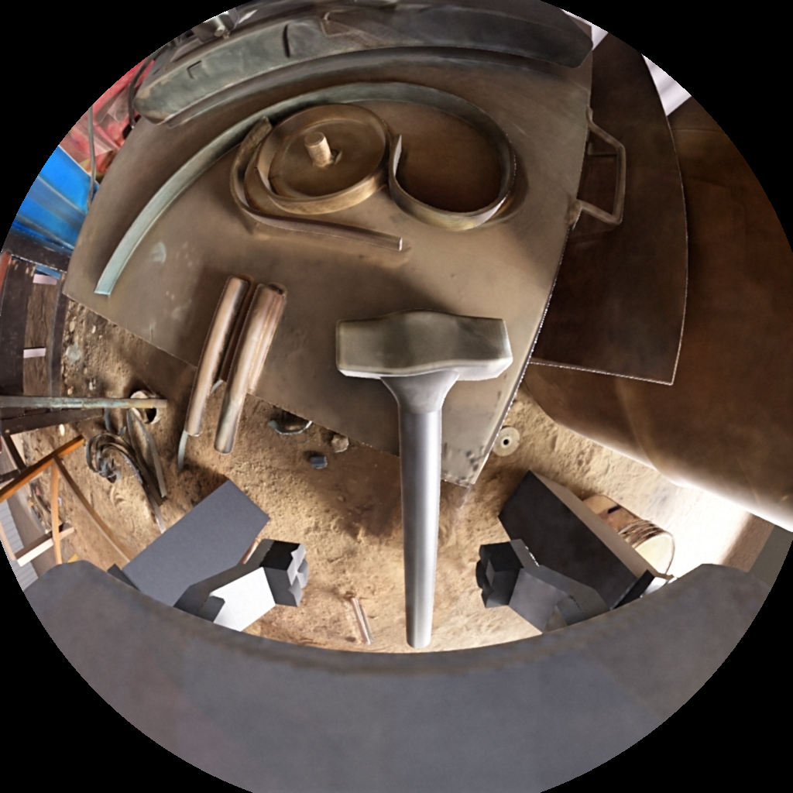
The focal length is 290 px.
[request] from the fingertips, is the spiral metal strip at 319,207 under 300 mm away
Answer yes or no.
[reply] yes
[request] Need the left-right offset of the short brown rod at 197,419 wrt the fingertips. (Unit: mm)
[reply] left 150 mm
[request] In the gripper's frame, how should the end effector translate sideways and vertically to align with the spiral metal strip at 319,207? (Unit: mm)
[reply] left 51 mm and up 172 mm
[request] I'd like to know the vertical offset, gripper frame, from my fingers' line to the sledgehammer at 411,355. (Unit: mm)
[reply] up 68 mm
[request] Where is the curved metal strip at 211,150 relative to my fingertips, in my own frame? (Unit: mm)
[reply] left 156 mm, up 255 mm and forward 98 mm
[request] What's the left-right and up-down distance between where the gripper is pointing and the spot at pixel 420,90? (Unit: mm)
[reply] right 21 mm and up 287 mm
